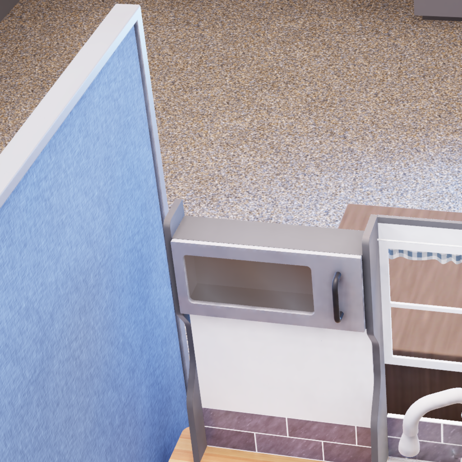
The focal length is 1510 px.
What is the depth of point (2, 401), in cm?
214.0
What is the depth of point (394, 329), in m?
2.812
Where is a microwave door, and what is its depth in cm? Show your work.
Position in the image: (198, 270)
Edge pixels: (175, 277), (363, 294)
Size in pixels = sqrt((363 - 175)^2 + (294 - 277)^2) = 189 px
Real size: about 32.1 cm
Distance = focal length * real size / size in pixels = 1510 * 32.1 / 189 = 256.5 cm
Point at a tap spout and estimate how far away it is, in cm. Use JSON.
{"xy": [425, 405], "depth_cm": 248.8}
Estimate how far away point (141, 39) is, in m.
2.543
